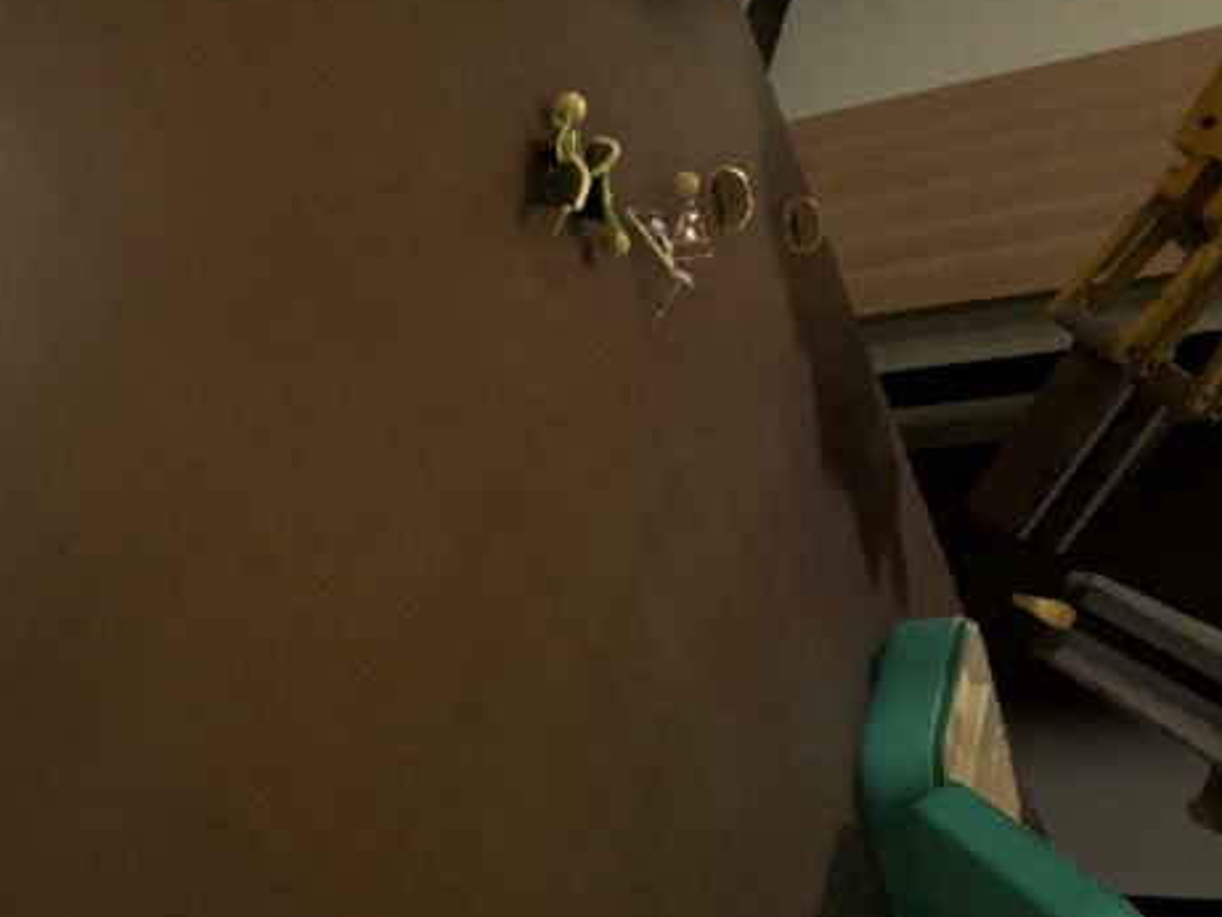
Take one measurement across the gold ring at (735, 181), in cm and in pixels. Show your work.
True size: about 2.0 cm
Edges: (727, 166), (727, 233)
Size in the image = 233 - 166 = 67 px
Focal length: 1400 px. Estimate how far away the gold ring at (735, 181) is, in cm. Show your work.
Distance from the camera = focal length * true size / size in the image = 1400 * 2.0 / 67 = 41.8 cm
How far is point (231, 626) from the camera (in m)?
0.20
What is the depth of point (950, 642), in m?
0.49
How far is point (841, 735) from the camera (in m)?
0.45
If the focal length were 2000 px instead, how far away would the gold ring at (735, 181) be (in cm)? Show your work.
Distance from the camera = focal length * true size / size in the image = 2000 * 2.0 / 67 = 59.7 cm
